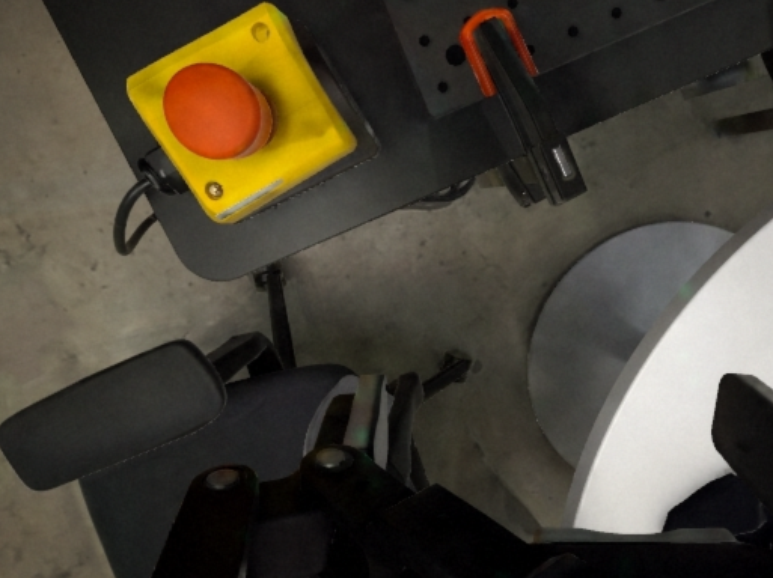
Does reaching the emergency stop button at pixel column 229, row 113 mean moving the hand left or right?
left
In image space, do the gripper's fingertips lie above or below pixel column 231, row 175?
below
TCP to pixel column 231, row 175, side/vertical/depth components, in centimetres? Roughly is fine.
12 cm to the left / 4 cm up / 13 cm forward
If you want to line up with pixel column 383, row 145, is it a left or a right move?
left
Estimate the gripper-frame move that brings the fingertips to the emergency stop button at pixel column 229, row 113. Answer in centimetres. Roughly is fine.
11 cm to the left / 7 cm up / 9 cm forward
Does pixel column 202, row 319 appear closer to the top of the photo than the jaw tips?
yes
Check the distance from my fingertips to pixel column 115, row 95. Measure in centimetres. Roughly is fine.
about 28 cm
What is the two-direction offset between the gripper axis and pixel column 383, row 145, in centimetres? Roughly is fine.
6 cm to the left / 5 cm up
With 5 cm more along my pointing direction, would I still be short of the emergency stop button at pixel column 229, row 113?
yes
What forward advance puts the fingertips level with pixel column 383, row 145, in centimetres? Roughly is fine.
about 19 cm
